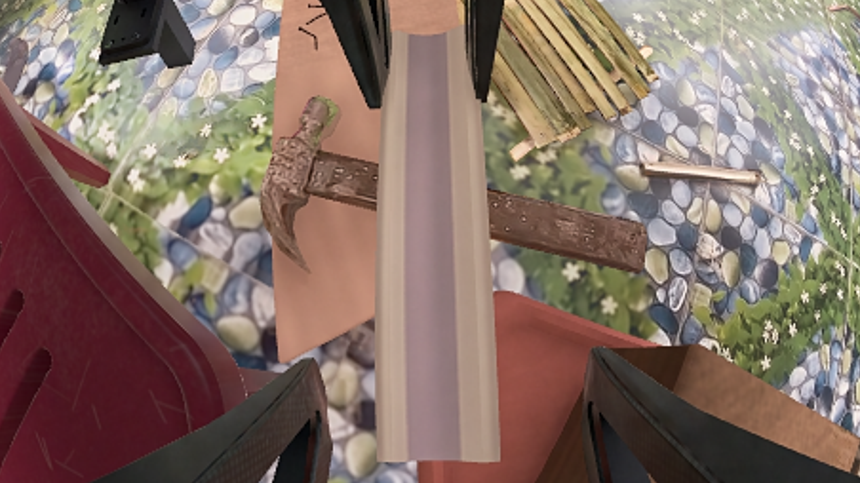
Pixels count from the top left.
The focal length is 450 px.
gripper lateral delta to the rusty brown hammer at 295,154: 0.102 m to the left
gripper lateral delta to pixel 476,341: 0.006 m to the right
gripper lateral delta to pixel 103,421: 0.174 m to the left
Up/down to aim the jaws at pixel 103,421 (camera frame): Down
fingertips to pixel 103,421 along approach axis: 0.034 m
